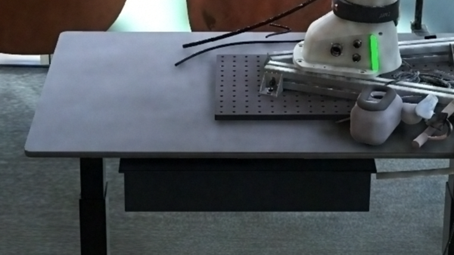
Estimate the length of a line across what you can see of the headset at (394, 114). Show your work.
True size ≈ 18.6 cm
Edges: (350, 114), (447, 114)
Size in pixels = 447 - 350 = 97 px
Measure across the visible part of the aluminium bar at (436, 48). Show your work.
True size ≈ 5.1 cm
Edges: (436, 38), (438, 61)
Size in pixels = sqrt((438 - 436)^2 + (61 - 38)^2) = 23 px
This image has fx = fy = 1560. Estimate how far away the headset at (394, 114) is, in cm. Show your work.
Distance = focal length * true size / size in pixels = 1560 * 18.6 / 97 = 299.1 cm
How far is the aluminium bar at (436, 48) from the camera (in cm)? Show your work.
Distance = focal length * true size / size in pixels = 1560 * 5.1 / 23 = 345.9 cm
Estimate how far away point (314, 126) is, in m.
3.066
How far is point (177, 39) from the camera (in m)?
3.477
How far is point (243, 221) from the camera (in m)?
4.409
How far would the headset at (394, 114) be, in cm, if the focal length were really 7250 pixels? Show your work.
Distance = focal length * true size / size in pixels = 7250 * 18.6 / 97 = 1390.2 cm
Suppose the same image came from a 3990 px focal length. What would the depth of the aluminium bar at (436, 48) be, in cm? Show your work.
Distance = focal length * true size / size in pixels = 3990 * 5.1 / 23 = 884.7 cm
